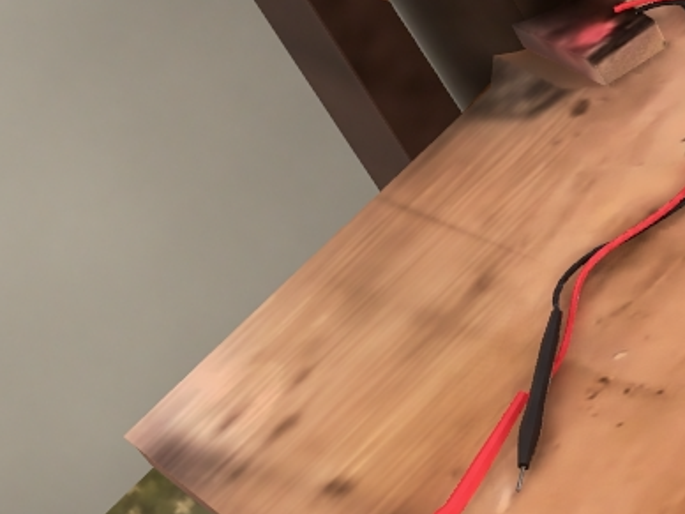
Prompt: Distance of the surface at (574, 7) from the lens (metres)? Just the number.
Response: 1.31

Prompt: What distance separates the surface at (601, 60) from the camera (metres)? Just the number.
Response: 1.27

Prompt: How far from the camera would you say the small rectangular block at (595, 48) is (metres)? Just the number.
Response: 1.28

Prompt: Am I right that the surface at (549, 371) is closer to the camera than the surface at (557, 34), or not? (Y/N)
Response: Y.

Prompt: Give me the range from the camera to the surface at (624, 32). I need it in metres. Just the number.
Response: 1.27

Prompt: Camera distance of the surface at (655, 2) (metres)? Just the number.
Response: 1.27

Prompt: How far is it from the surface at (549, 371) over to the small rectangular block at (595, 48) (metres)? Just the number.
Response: 0.24

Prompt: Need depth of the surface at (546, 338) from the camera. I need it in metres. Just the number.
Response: 1.14

